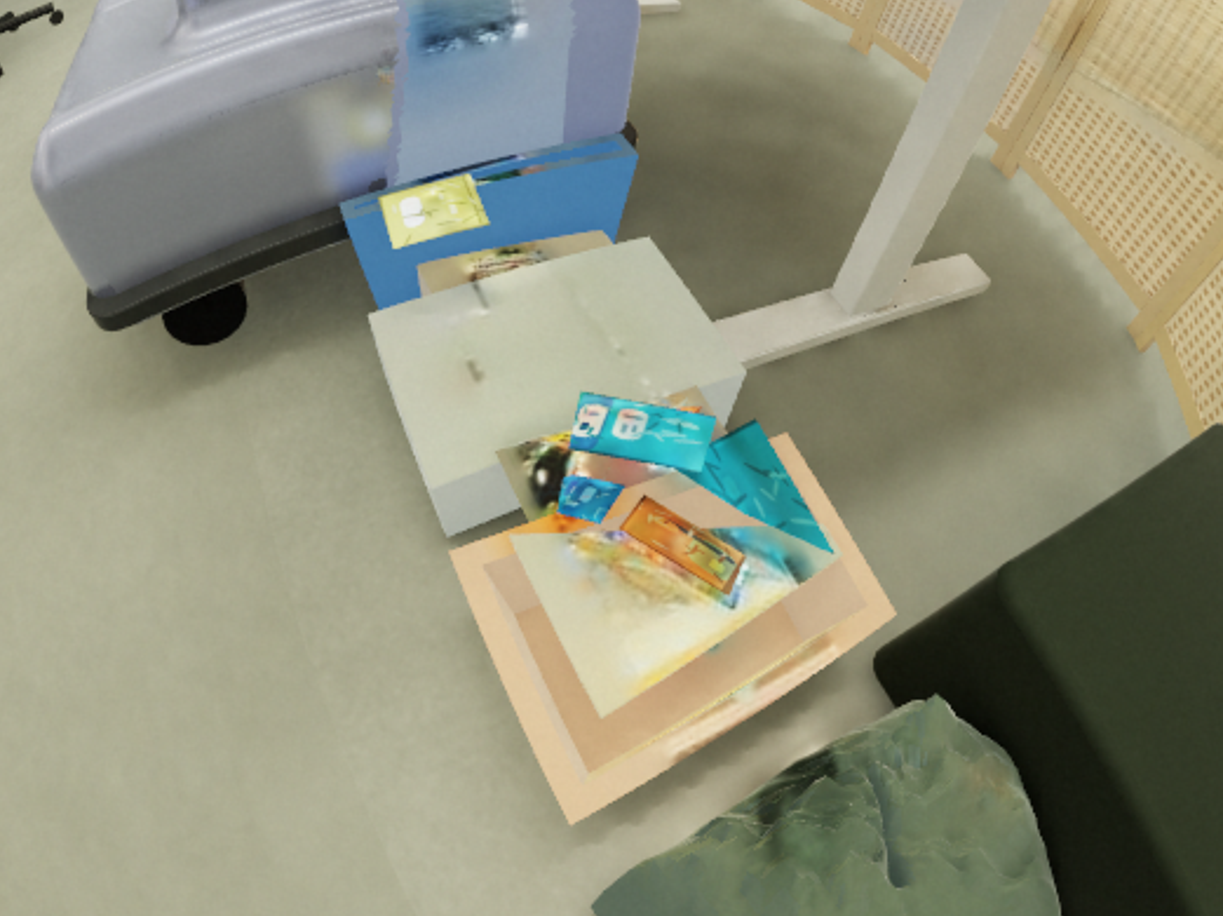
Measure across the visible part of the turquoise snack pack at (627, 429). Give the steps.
True span ~ 11.5 cm
Edges: (575, 420), (708, 444)
Span in the image = sqrt((708 - 575)**2 + (444 - 420)**2) = 135 px
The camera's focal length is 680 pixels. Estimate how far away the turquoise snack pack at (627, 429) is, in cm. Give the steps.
Depth = focal length * true span / span in the image = 680 * 11.5 / 135 = 57.9 cm
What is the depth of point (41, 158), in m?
0.41
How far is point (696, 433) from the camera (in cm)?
57.9
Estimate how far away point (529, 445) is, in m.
0.61
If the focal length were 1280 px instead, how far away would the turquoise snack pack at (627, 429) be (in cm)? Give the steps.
Depth = focal length * true span / span in the image = 1280 * 11.5 / 135 = 109.0 cm
